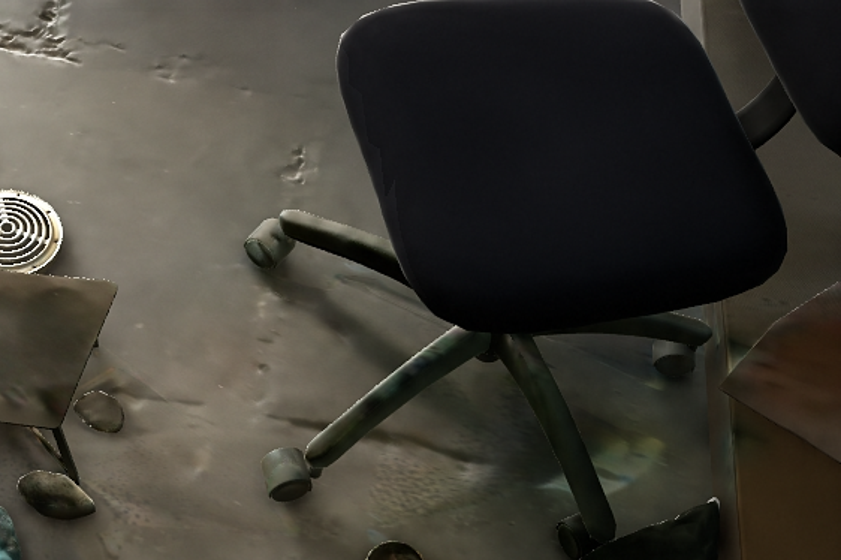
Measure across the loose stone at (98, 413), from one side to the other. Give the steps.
Real span ≈ 4.8 cm
Opposite edges: (88, 424), (115, 398)
Span in pixels = √((115 - 88)² + (424 - 398)²) = 37 px
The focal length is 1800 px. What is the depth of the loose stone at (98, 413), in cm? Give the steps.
Depth = focal length · real span / span in pixels = 1800 · 4.8 / 37 = 233.5 cm
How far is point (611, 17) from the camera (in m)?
2.13
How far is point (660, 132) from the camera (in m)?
2.02
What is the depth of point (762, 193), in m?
2.01
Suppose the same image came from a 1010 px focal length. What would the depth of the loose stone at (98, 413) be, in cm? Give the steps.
Depth = focal length · real span / span in pixels = 1010 · 4.8 / 37 = 131.0 cm
